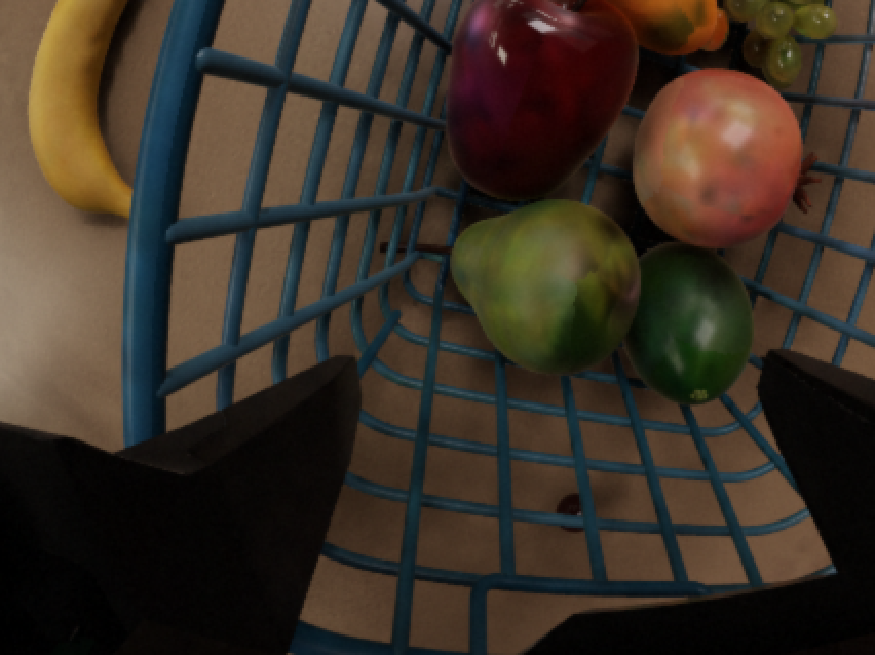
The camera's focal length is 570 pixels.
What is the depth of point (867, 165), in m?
0.293
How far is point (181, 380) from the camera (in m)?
0.096
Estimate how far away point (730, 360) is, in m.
0.211
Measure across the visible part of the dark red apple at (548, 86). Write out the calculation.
Actual span ≈ 6.6 cm
Edges: (448, 86), (632, 86)
Span in the image = 632 - 448 = 184 px
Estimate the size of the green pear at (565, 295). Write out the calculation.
Actual span ≈ 6.9 cm
Edges: (499, 215), (611, 352)
Span in the image = √((611 - 499)² + (352 - 215)²) = 177 px
